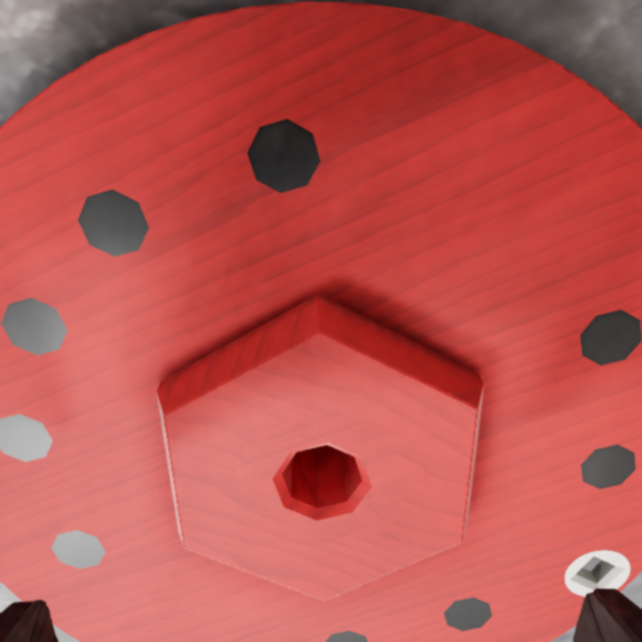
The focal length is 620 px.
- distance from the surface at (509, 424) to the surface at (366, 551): 4cm
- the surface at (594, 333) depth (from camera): 11cm
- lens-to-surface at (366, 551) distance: 13cm
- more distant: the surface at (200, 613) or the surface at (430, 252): the surface at (200, 613)
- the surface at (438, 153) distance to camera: 10cm
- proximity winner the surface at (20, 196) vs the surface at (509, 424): the surface at (20, 196)
